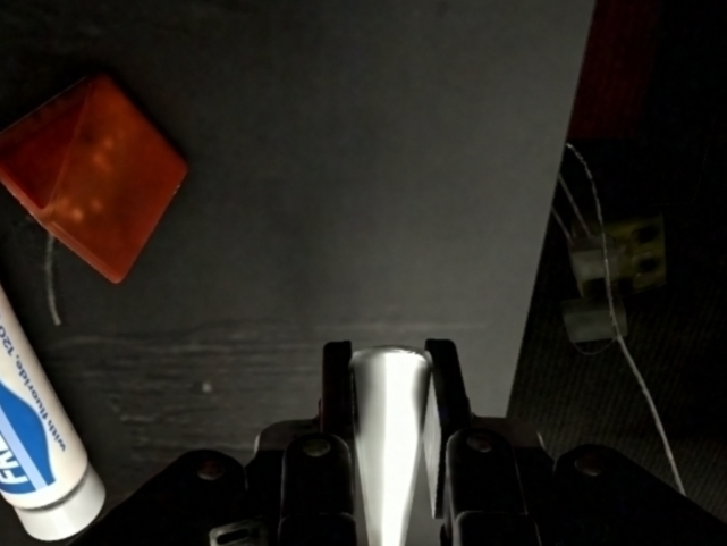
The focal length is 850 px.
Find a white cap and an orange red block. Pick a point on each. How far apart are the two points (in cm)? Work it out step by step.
White cap: at (62, 526), depth ≈ 32.0 cm
Orange red block: at (62, 156), depth ≈ 23.3 cm
Difference in the image plane ≈ 12.8 cm
Depth difference = 32.0 - 23.3 = 8.7 cm
Distance = sqrt(difference in the image plane^2 + depth difference^2) = sqrt(12.8^2 + 8.7^2) = 15.5 cm
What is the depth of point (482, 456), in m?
0.148
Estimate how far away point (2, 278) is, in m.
0.284
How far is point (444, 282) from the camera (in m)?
0.290
